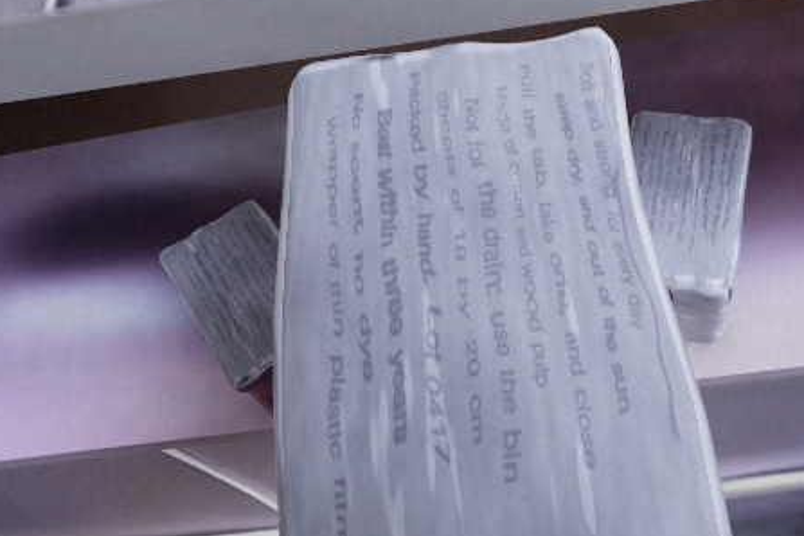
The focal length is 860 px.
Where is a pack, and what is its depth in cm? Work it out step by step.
Location: (427, 416)
Edges: (273, 355), (685, 343)
Apparent span = √((685 - 273)² + (355 - 343)²) = 412 px
Real span ≈ 6.0 cm
Depth = focal length × real span / apparent span = 860 × 6.0 / 412 = 12.5 cm
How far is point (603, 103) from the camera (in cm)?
14.4
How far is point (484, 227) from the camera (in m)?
0.133
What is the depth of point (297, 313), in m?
0.128
